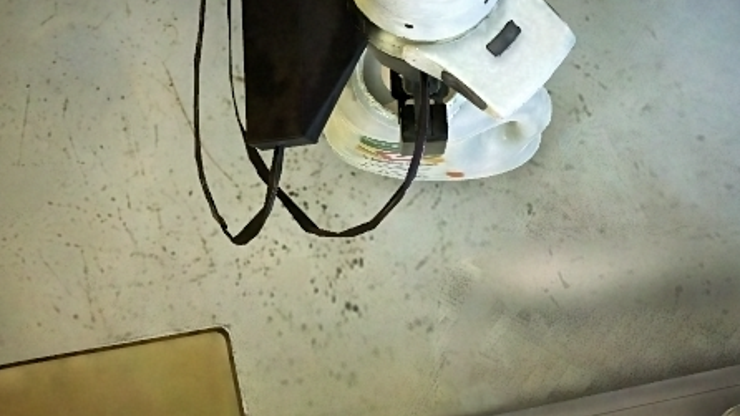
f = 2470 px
**Question:** Work out how far the point at (437, 280) is from the camera's viewpoint.
**Answer:** It's roughly 1.73 m from the lens.

**Question:** Estimate the camera's range to the point at (395, 382).
**Answer:** Roughly 1.71 m from the viewpoint.

**Question:** What is the Euclidean distance between the point at (437, 280) and the point at (702, 335)?
**Answer:** Roughly 0.19 m in a straight line.

